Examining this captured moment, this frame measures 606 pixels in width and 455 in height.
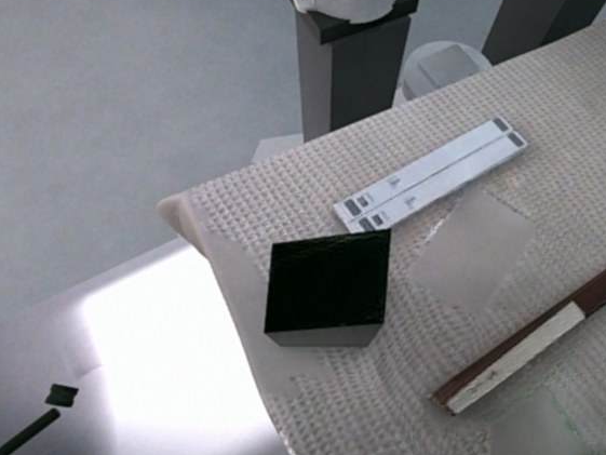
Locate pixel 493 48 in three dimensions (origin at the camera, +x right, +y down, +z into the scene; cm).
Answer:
(46.5, -43.2, 100.8)

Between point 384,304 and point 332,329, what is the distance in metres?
0.05

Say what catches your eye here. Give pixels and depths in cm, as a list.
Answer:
- long white slab (403, 190): 50.5 cm
- black box (311, 290): 36.6 cm
- dark red folding fan (465, 386): 38.8 cm

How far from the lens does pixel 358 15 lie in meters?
0.62

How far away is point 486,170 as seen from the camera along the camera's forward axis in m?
0.51

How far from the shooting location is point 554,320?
420mm

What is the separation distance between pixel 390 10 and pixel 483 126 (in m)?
0.24

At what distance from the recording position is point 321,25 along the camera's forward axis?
626mm

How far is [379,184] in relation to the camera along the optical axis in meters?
0.51

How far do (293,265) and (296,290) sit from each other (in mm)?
24

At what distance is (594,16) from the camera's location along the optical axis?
0.88 meters

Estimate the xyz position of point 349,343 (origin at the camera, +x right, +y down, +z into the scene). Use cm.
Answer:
(4.9, 12.1, 41.4)

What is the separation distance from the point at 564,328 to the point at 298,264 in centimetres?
29.7

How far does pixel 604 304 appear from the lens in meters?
0.43

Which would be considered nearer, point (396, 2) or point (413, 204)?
point (413, 204)

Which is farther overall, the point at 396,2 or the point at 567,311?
the point at 396,2

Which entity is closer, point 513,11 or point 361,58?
point 361,58

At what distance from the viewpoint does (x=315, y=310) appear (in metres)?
0.36
